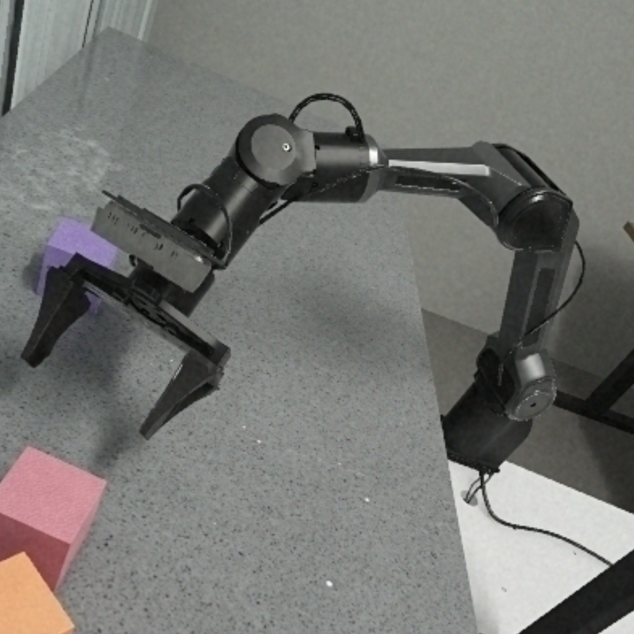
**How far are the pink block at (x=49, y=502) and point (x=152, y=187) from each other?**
Roughly 62.7 cm.

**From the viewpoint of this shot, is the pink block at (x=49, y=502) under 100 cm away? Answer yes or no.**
Yes.

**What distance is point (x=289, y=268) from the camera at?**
Roughly 96.3 cm.

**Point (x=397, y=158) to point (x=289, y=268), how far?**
Roughly 35.9 cm.

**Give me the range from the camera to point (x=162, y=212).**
Roughly 93.6 cm.

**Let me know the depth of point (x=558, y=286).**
Roughly 78.6 cm.

